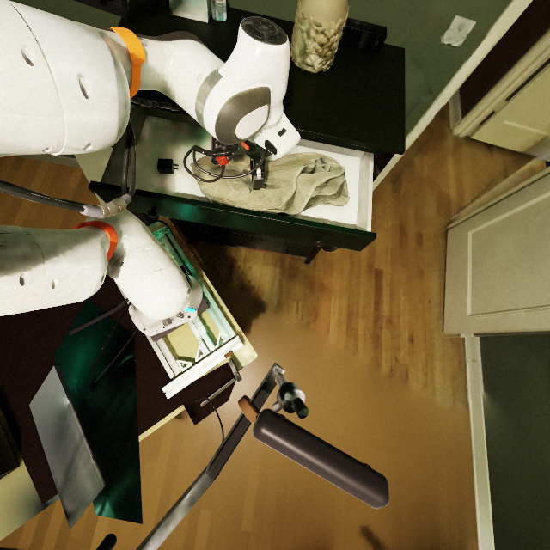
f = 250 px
Prompt: In this picture, how far from the camera is the spot at x=327, y=117?
Response: 73.1 cm

Prompt: Is the gap between the camera and the black rectangular box near x=373, y=34 smaller than 200 cm? Answer yes or no.
Response: Yes

Prompt: I'd like to know the distance between the black rectangular box near x=373, y=34 and the spot at x=239, y=252.
Response: 127.9 cm

Prompt: Along the viewing direction, how far away is the spot at x=30, y=79?
Response: 18.8 cm

Prompt: Tell me how far it is between the spot at x=327, y=117 and the spot at x=329, y=425.
Response: 160.9 cm

Prompt: From this vantage point, how far off is the spot at x=73, y=3?
Response: 88.1 cm

Prompt: the camera and the spot at x=24, y=498 more than 38 cm apart? Answer yes or no.
Response: Yes

Prompt: Find the depth of the spot at x=329, y=425.
Response: 154.7 cm

